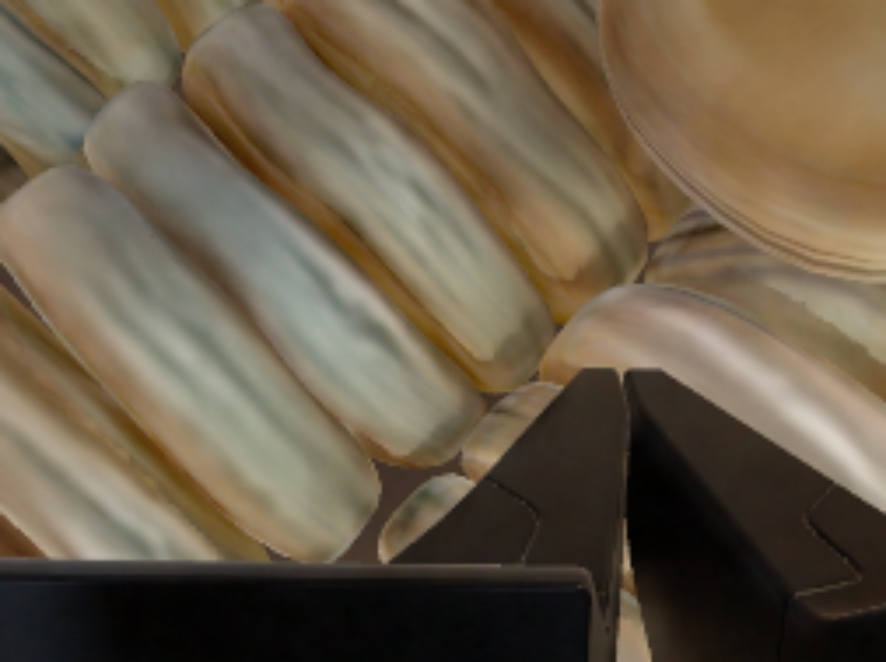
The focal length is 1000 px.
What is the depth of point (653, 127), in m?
0.16
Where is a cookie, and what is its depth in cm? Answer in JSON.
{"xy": [302, 457], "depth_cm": 17.2}
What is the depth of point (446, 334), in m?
0.20
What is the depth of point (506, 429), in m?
0.17
